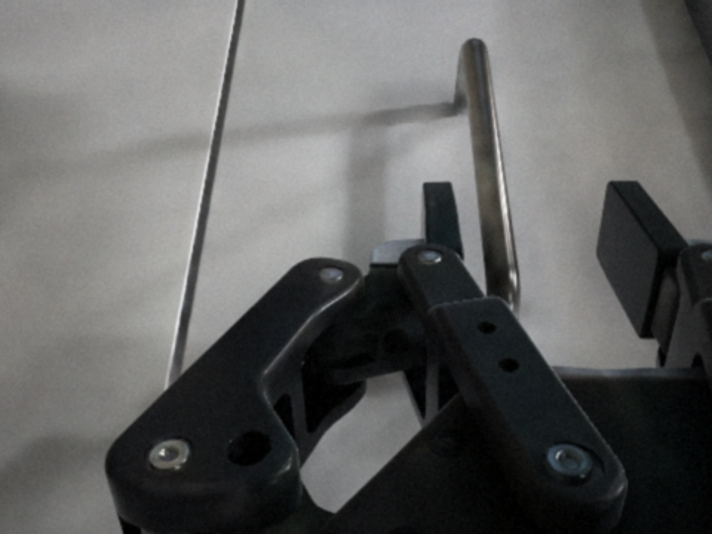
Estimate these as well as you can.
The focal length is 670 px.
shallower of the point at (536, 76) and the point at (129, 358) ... The point at (129, 358)
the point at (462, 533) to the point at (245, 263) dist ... 13.4 centimeters
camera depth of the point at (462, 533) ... 7.7 centimeters
